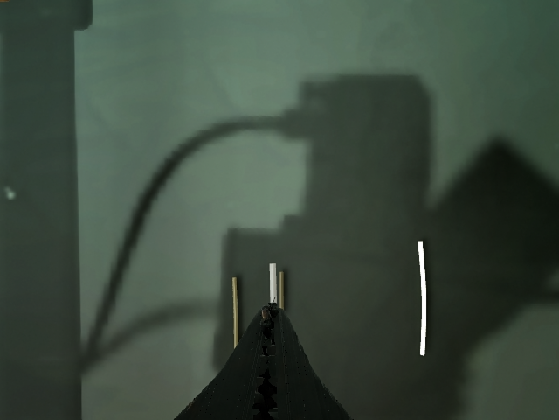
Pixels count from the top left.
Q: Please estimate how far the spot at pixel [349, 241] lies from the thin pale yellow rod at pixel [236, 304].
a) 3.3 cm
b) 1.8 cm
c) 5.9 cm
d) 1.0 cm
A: c)
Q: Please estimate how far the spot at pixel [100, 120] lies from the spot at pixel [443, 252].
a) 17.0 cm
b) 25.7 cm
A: a)
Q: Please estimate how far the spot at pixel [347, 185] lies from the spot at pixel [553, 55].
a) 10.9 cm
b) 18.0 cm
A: a)
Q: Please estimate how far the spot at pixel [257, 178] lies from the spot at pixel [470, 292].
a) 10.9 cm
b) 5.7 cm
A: a)
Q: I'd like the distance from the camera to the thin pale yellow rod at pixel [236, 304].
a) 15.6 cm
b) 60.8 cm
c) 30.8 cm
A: a)
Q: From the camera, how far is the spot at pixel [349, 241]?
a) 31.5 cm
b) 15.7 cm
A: b)
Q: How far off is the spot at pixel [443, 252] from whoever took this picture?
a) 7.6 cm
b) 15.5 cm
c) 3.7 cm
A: b)
